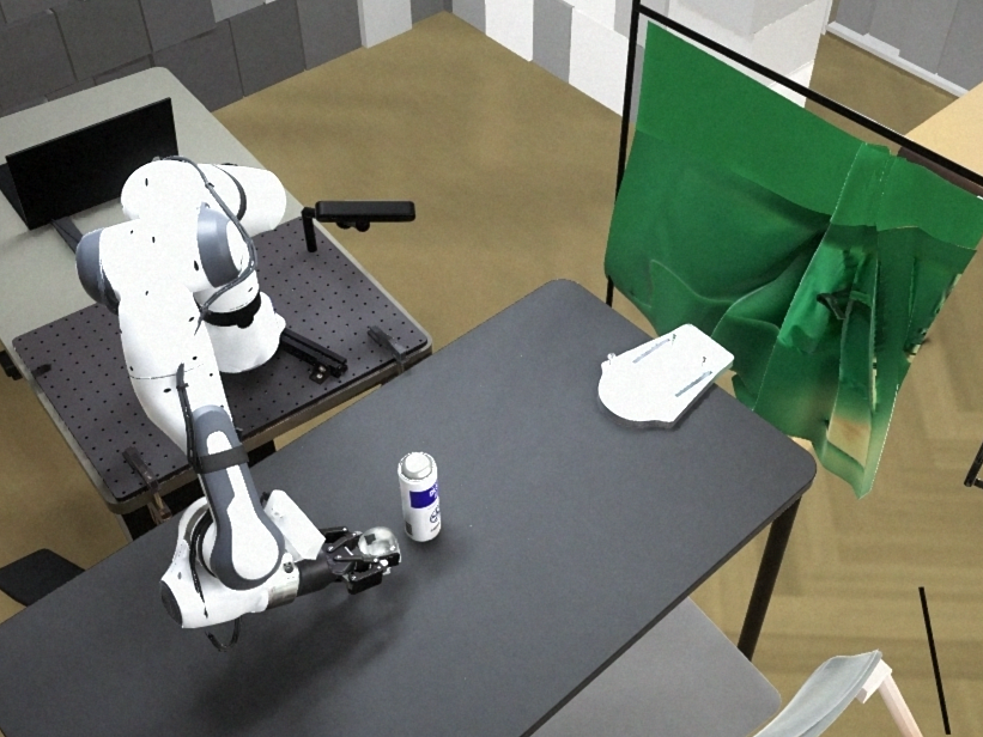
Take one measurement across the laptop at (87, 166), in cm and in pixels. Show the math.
Physical size ≈ 39.5 cm
Edges: (6, 197), (175, 134)
Size in the image = √((175 − 6)² + (197 − 134)²) = 180 px
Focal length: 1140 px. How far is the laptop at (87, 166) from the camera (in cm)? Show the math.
Depth = focal length × physical size / size in the image = 1140 × 39.5 / 180 = 250.2 cm
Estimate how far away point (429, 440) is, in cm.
205.3
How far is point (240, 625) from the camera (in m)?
1.720
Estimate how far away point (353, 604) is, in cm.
181.8
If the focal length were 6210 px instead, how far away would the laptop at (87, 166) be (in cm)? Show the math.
Depth = focal length × physical size / size in the image = 6210 × 39.5 / 180 = 1362.8 cm
